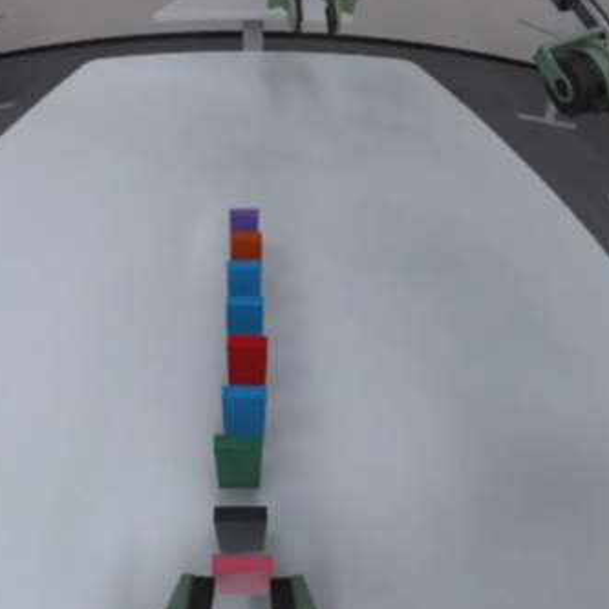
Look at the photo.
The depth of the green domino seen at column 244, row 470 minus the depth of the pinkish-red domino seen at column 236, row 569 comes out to 6.4 cm.
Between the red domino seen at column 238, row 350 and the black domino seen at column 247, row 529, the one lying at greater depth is the red domino.
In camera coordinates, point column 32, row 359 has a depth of 25.5 cm.
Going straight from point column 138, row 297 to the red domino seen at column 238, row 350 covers 11.8 cm.
